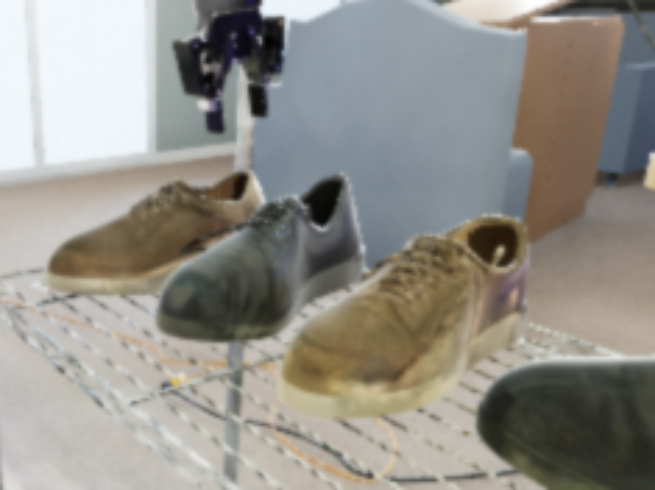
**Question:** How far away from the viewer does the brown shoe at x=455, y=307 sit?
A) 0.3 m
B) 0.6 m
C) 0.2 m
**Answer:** B) 0.6 m

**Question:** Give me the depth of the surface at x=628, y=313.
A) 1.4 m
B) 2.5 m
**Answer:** B) 2.5 m

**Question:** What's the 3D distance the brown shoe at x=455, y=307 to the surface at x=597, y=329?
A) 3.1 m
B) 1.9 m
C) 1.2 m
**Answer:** B) 1.9 m

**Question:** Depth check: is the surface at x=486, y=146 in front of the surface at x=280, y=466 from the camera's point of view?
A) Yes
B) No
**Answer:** B) No

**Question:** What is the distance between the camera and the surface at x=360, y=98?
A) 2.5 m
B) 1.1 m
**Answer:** A) 2.5 m

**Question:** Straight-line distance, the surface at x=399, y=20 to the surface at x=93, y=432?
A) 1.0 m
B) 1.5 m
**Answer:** B) 1.5 m

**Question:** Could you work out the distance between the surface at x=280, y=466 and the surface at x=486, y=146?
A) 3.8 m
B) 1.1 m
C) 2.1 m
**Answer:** B) 1.1 m

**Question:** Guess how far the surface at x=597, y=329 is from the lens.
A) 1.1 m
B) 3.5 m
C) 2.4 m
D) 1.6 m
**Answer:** C) 2.4 m

